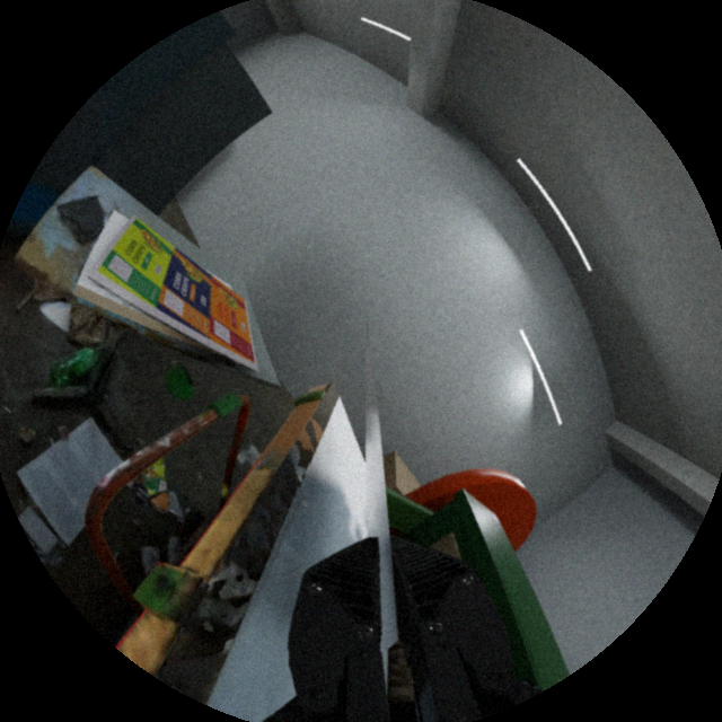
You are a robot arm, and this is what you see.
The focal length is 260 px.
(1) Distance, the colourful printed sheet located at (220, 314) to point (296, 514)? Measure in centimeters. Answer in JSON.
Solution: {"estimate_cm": 53.7}
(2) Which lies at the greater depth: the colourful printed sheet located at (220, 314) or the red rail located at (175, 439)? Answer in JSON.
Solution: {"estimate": "colourful printed sheet"}
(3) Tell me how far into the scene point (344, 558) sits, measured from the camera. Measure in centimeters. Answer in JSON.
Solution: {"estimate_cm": 8.3}
